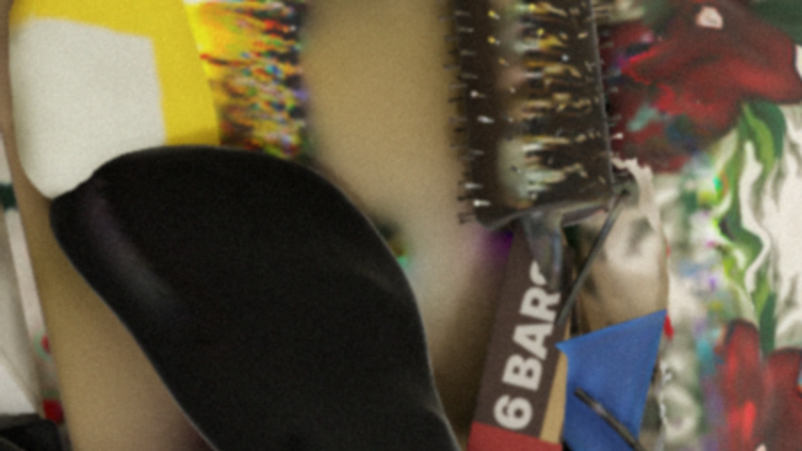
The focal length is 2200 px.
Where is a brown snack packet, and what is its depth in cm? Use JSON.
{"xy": [527, 361], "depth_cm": 71.8}
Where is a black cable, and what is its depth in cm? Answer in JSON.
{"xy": [623, 432], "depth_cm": 71.6}
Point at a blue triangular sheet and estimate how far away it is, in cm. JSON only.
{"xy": [605, 357], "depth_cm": 72.6}
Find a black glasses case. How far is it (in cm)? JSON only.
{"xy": [314, 341], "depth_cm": 69.0}
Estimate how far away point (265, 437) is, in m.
0.67
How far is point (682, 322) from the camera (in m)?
0.73
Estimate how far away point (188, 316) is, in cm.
69.1
